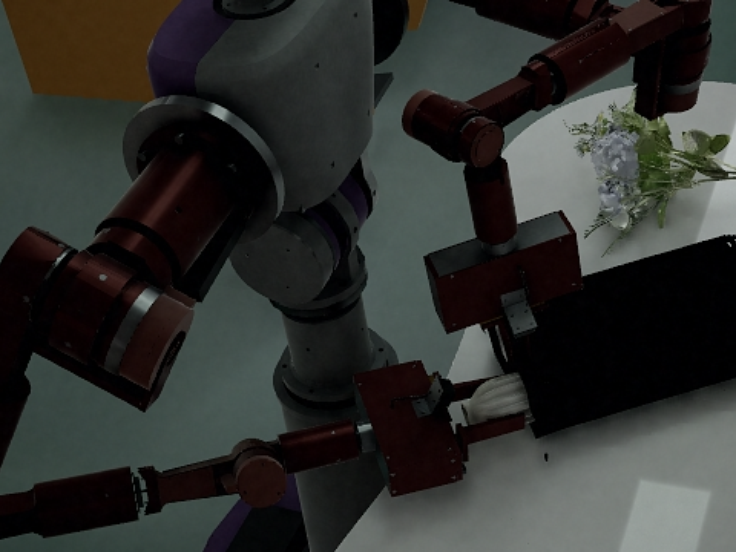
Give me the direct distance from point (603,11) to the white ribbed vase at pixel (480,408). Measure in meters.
0.50 m.
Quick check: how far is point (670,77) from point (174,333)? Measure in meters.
0.73 m.
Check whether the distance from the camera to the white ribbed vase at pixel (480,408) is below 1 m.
No.
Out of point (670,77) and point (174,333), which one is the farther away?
Point (670,77).
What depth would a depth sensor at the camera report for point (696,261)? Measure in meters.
1.86 m.
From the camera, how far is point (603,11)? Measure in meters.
1.85 m.
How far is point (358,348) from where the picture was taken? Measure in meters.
1.89 m.
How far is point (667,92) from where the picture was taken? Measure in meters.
1.83 m.
